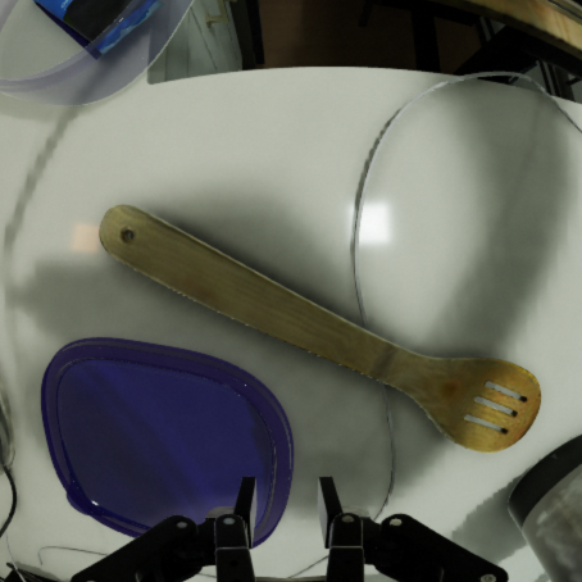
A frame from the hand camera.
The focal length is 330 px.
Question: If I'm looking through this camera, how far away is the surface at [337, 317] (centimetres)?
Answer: 16.1

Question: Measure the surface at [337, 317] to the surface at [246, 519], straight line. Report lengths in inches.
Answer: 4.1

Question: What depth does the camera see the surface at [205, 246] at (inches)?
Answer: 6.0

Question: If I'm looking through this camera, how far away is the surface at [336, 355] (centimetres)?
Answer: 16.3

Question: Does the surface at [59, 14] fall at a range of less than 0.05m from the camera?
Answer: No

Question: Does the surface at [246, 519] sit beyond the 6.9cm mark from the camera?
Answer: Yes

